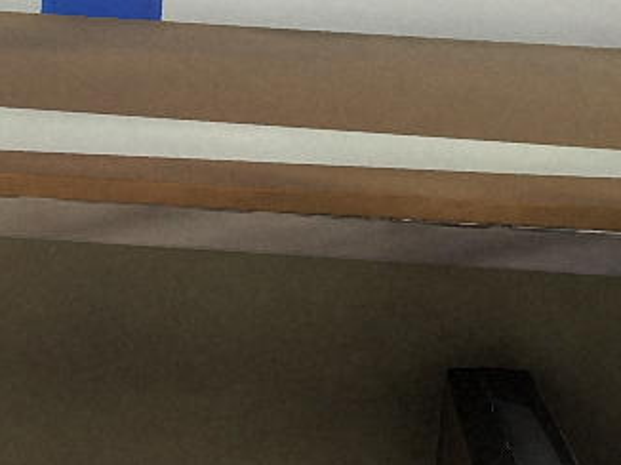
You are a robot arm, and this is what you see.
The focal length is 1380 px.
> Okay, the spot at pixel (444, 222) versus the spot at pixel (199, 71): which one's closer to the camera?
the spot at pixel (444, 222)
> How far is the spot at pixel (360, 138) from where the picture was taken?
approximately 18.0 centimetres
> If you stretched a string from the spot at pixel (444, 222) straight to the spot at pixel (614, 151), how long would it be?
approximately 3.4 centimetres
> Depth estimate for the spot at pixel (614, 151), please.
approximately 18.4 centimetres
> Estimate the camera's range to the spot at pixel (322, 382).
approximately 16.6 centimetres
